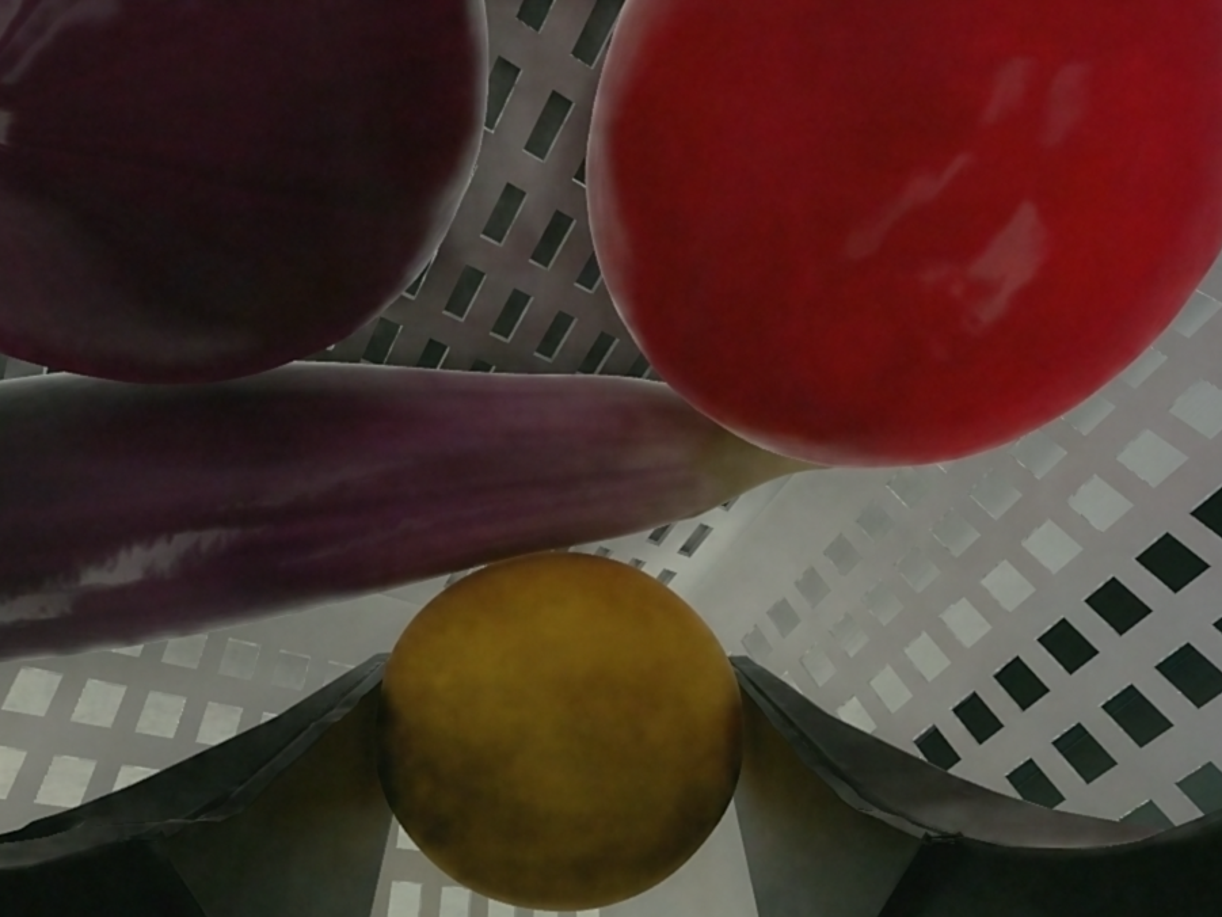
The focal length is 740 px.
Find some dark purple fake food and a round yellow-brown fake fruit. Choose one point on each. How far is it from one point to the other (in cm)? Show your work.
Dark purple fake food: at (163, 497), depth ≈ 10.5 cm
Round yellow-brown fake fruit: at (564, 761), depth ≈ 10.0 cm
Offset in the image plane ≈ 6.7 cm
Depth offset = 10.5 - 10.0 = 0.5 cm
Total distance = √(offset in the image plane² + depth offset²) = √(6.7² + 0.5²) = 6.7 cm
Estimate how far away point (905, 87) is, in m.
0.062
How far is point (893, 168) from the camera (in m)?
0.064
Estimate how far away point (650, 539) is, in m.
0.184
